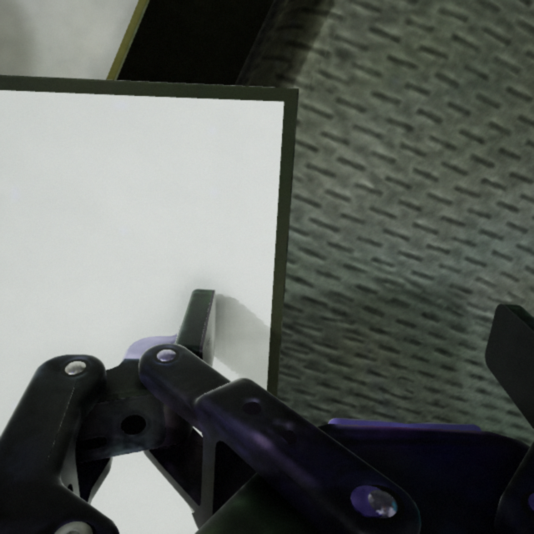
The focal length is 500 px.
Where's the surface at (521, 78) relative to the claw, left or right?
Answer: right
Does the surface at (11, 73) appear on the right-hand side relative to the gripper? (yes/no)
Answer: No.
Forward gap along the tool axis between gripper tips and the surface at (11, 73)? Measure in inches.
Answer: 2.2
How far is the surface at (316, 312) from the end of the gripper fingers? Measure in inches.
Answer: 5.3
gripper pushed 7 inches where it points... still short of the surface at (521, 78)? (yes/no)
Answer: No.
